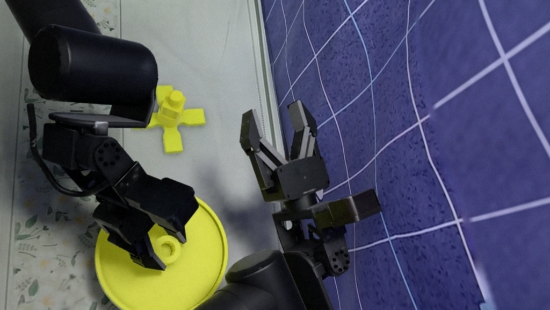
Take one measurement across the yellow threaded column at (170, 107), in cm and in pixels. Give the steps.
Real size ≈ 4.0 cm
Opposite edges: (160, 105), (183, 111)
Size in the image = √((183 - 160)² + (111 - 105)²) = 24 px
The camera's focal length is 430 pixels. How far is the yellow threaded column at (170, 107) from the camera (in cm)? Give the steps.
Distance = focal length × real size / size in the image = 430 × 4.0 / 24 = 71.7 cm
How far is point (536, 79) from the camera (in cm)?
31.6
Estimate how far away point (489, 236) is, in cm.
38.1
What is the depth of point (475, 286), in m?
0.402
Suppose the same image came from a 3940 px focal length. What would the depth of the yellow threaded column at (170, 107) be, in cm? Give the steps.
Distance = focal length × real size / size in the image = 3940 × 4.0 / 24 = 656.7 cm
